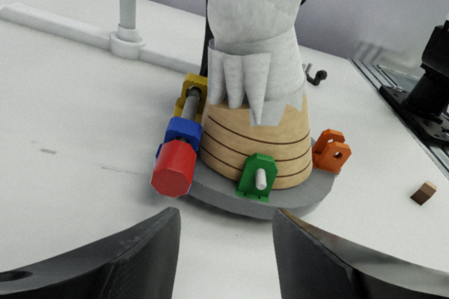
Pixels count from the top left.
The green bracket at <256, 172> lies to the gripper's right.
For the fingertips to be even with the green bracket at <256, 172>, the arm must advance 6.5 centimetres.
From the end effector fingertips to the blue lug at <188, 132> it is 9.0 centimetres.
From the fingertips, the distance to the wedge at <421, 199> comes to 30.4 centimetres.
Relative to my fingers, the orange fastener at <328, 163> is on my right.
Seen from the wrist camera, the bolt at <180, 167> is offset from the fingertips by 2.5 centimetres left.
